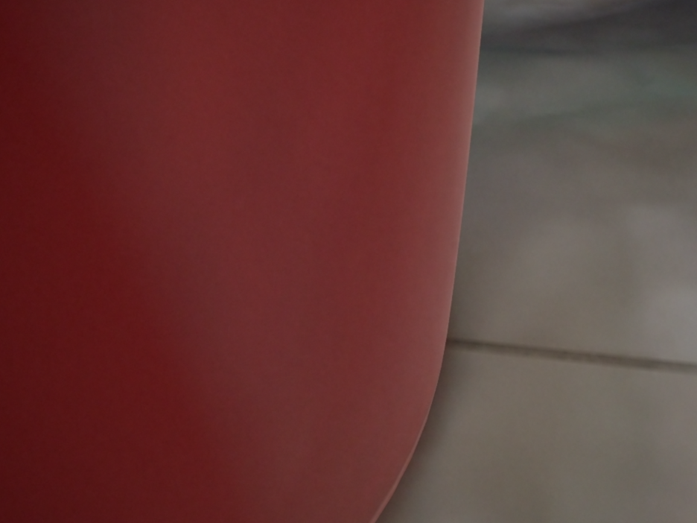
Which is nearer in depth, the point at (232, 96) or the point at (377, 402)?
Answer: the point at (232, 96)
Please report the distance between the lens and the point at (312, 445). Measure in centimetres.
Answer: 13.3 cm
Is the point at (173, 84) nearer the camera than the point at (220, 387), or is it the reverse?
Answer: the point at (173, 84)
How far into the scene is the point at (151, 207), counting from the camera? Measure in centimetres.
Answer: 7.6 cm
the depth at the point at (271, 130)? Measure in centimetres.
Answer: 8.4 cm
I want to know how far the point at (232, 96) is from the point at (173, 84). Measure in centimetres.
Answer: 0.8 cm
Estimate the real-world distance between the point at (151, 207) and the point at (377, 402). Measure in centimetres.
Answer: 8.5 cm
